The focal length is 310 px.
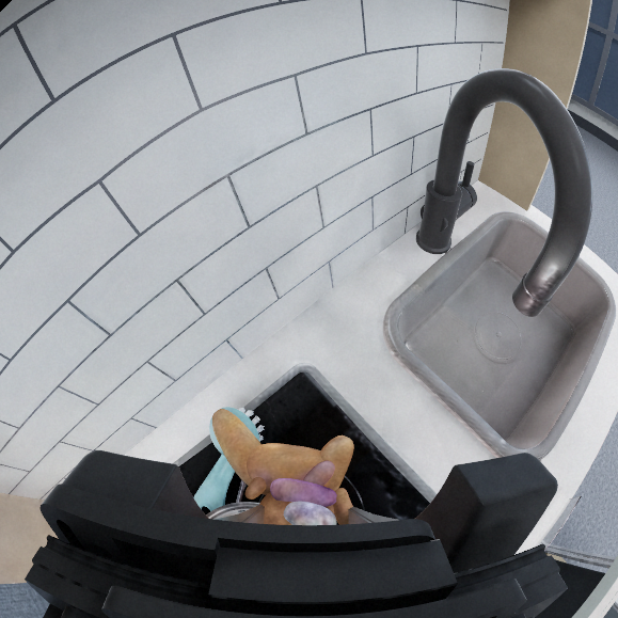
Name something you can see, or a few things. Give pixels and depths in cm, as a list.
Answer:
- tap spout (540, 98): 8.9 cm
- orange brown stuffed bunny (301, 497): 12.2 cm

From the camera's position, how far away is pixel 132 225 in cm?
12.1

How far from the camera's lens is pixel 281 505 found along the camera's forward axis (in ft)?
0.40

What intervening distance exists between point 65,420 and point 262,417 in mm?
146

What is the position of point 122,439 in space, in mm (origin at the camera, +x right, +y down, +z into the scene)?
(-155, 105, 205)

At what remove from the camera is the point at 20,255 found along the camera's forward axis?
0.09m

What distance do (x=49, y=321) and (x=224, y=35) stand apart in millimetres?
151

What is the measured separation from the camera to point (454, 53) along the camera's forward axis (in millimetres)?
160

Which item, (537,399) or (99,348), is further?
(537,399)

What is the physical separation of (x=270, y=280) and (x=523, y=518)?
0.20 meters

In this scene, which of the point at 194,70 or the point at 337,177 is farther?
the point at 337,177

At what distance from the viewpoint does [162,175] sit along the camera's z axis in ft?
0.38

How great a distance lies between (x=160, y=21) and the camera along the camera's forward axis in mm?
69

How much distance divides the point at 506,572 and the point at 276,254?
0.640 ft

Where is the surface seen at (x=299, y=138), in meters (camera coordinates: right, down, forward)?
(-0.006, -0.092, 0.149)

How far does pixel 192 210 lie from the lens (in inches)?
5.46

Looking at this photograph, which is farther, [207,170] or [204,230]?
[204,230]

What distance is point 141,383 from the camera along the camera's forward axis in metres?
0.19
